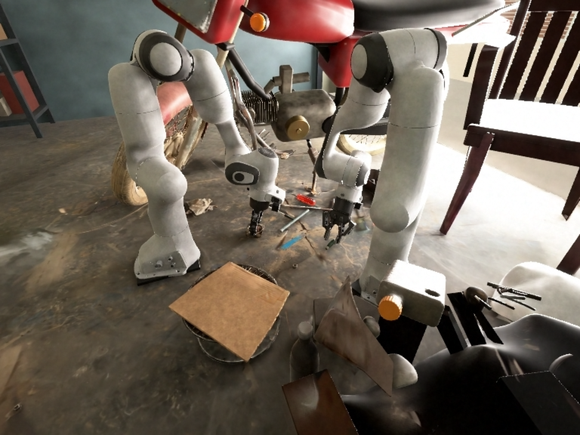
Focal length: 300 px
the scrap panel near (332, 333) or the chair near (498, 128) farther away - The chair
the bottle near (306, 358) or the crumpled rag near (194, 206) farther away - The crumpled rag
camera depth of the surface at (424, 63) - 25.3 in
measured depth of the surface at (504, 408) - 20.3 in
